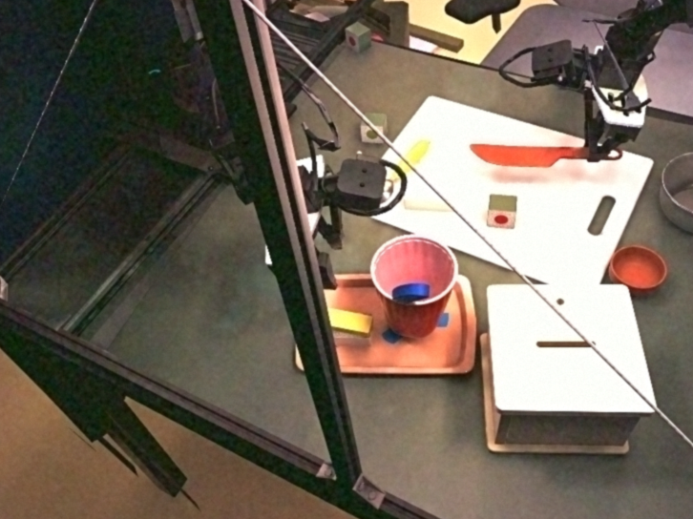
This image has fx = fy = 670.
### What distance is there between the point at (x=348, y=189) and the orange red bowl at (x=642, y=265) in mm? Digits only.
435

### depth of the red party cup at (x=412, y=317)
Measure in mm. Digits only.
772

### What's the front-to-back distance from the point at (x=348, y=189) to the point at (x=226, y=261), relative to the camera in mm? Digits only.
281

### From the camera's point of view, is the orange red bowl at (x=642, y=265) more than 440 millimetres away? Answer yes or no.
yes

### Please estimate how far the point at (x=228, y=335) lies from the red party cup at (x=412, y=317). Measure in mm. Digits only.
253

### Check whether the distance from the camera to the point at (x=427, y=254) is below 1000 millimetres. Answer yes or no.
yes

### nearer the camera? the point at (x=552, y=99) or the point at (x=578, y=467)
point at (x=578, y=467)

